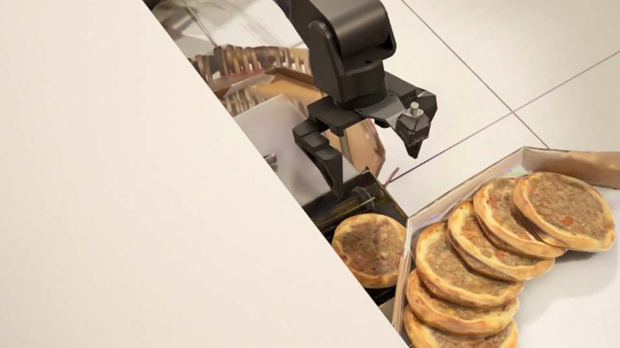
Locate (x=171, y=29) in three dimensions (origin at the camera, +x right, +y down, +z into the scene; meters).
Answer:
(-0.378, -0.393, 2.574)

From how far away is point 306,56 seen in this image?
1988 millimetres

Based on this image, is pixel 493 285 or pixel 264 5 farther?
pixel 264 5

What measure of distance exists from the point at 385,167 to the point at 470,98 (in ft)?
1.012

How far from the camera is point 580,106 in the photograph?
2379 millimetres

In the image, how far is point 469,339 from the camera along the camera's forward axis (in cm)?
82.2

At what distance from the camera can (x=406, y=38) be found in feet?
8.300

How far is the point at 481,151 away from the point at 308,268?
1.932 metres

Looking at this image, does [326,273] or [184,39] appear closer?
[326,273]

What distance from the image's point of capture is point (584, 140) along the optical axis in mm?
2318

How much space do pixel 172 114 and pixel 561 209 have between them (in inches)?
20.19

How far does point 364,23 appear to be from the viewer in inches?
36.23

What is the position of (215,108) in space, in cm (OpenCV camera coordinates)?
(-4.8, -3.3, 48.2)

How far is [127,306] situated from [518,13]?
2300 mm

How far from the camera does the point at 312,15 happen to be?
93.6cm

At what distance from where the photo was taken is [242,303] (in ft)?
1.373
